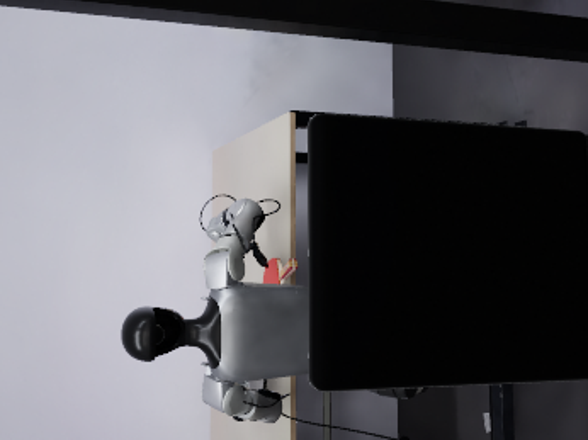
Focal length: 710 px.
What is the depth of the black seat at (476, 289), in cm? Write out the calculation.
True span ≈ 43.2 cm
Edge pixels: (476, 124), (476, 385)
Span in the image = 385 - 124 = 261 px
Depth = focal length × true span / span in the image = 710 × 43.2 / 261 = 117.5 cm
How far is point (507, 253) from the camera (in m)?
1.186
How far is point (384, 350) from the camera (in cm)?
111.2
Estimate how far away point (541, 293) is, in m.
1.197
